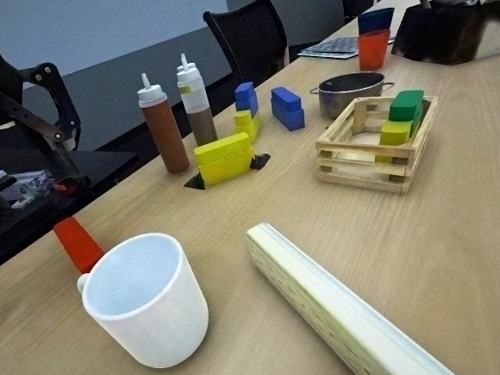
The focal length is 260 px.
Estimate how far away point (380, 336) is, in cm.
15.7
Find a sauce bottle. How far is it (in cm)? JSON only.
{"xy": [203, 115], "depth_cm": 51.3}
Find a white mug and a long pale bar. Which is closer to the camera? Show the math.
White mug: pixel (121, 295), depth: about 23.4 cm
Long pale bar: pixel (298, 278), depth: about 20.2 cm
Comparison: 20.2 < 23.4
Closer: long pale bar
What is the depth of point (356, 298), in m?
0.178
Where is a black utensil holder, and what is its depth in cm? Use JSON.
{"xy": [423, 34], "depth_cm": 66.2}
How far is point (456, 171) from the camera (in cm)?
32.6
